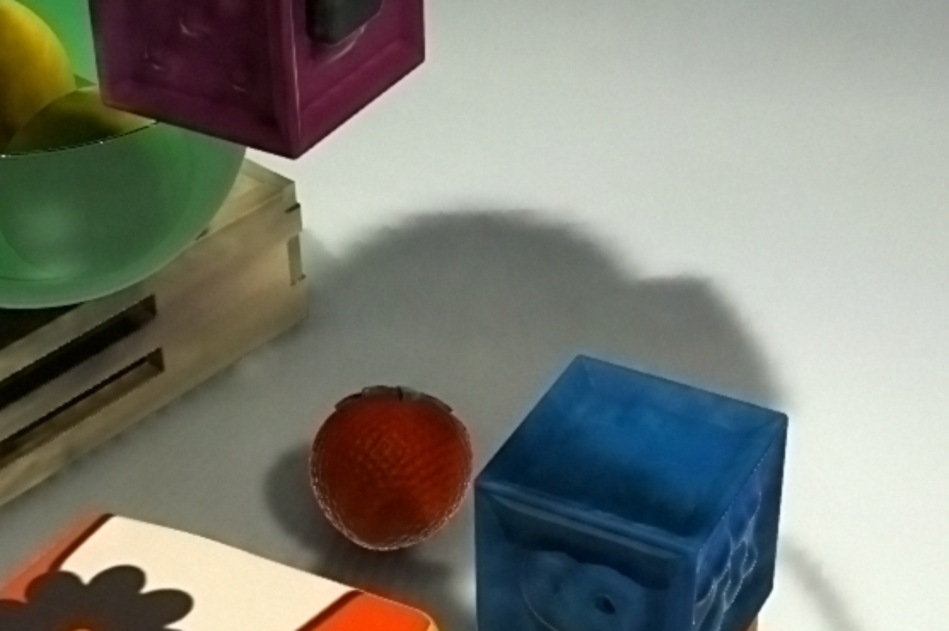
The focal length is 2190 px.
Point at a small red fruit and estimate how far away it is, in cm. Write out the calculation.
Pixel: (374, 473)
Opposite edges: (331, 523), (448, 406)
Size in the image = √((448 − 331)² + (523 − 406)²) = 165 px
Actual size ≈ 4.7 cm
Distance from the camera = focal length × actual size ÷ size in the image = 2190 × 4.7 ÷ 165 = 62.4 cm
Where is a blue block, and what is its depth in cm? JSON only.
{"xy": [632, 515], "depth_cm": 48.0}
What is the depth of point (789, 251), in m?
0.747
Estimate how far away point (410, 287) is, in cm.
73.7
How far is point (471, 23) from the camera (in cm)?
88.5
